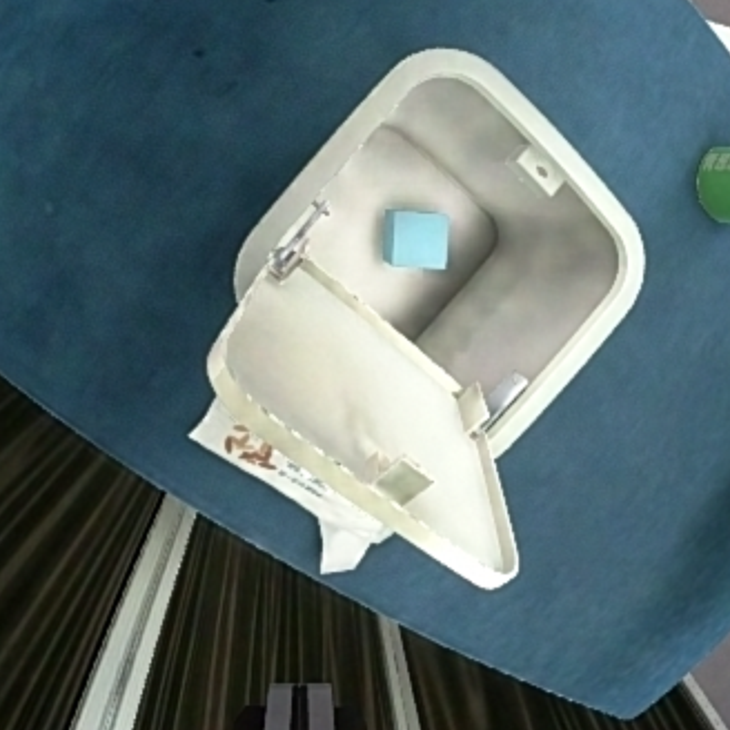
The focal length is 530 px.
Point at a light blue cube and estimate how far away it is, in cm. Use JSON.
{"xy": [430, 248], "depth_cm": 32.3}
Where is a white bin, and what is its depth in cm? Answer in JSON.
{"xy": [533, 301], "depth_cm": 27.7}
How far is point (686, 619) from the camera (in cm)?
50.0
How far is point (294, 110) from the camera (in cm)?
33.2
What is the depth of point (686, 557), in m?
0.465
